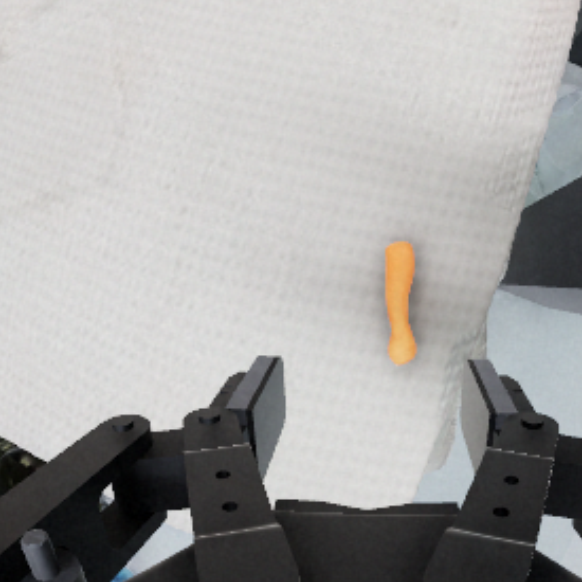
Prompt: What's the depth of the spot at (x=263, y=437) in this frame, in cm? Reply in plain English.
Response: From where the picture was taken, the spot at (x=263, y=437) is about 13.0 cm away.

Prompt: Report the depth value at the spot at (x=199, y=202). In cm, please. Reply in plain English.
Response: The spot at (x=199, y=202) is at a depth of 33.8 cm.

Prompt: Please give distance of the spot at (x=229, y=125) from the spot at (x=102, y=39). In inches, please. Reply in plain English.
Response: The straight-line distance between the spot at (x=229, y=125) and the spot at (x=102, y=39) is 5.0 in.

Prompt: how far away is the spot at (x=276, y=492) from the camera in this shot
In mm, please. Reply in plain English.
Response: The spot at (x=276, y=492) has a depth from the camera of 333 mm.

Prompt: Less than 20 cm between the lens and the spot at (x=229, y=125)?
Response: no

